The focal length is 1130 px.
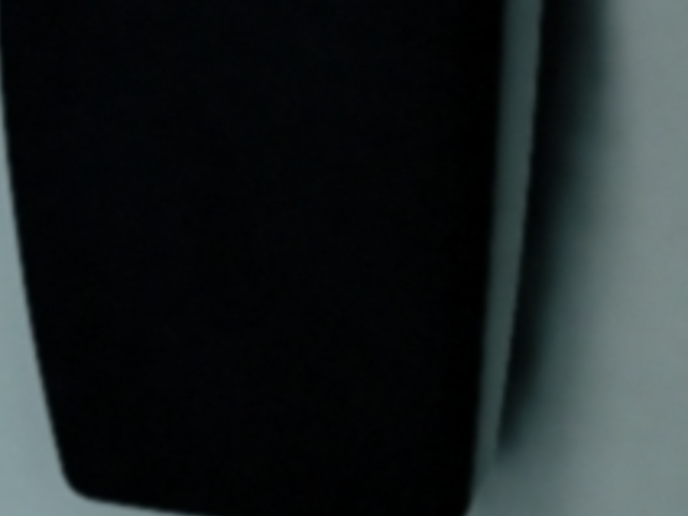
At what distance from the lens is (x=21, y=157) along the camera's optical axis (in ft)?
0.373

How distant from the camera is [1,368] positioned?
5.91 inches

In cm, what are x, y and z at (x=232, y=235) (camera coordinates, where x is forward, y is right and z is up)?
(10.8, -1.0, 0.2)

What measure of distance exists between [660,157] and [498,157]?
3.0 centimetres

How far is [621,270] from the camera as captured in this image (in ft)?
0.419

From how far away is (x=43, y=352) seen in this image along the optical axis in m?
0.118

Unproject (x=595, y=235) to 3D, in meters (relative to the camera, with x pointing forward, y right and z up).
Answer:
(0.128, 0.029, 0.003)

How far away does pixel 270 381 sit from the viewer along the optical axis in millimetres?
111

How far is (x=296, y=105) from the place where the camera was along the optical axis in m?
0.104

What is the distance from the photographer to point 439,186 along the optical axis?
4.04 inches

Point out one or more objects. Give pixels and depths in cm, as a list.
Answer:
- black seat belt buckle (238, 173): 10.7 cm

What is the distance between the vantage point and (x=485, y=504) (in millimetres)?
134
